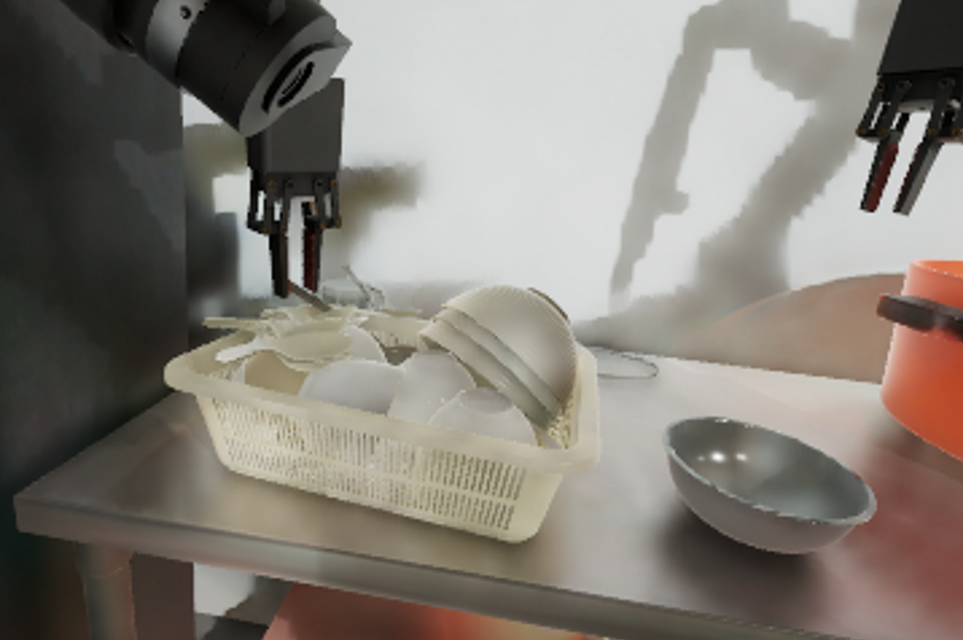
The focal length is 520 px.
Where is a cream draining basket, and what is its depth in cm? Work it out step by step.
Position in the image: (200, 364)
Edge pixels: (207, 428), (599, 447)
Span in pixels = sqrt((599 - 207)^2 + (447 - 428)^2) = 392 px
Physical span: about 33.8 cm
Depth = focal length * physical span / span in pixels = 520 * 33.8 / 392 = 44.8 cm
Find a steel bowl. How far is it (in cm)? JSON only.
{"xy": [711, 474], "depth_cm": 53.8}
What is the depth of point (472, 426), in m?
0.439
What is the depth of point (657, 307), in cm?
90.9
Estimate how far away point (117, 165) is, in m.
0.507
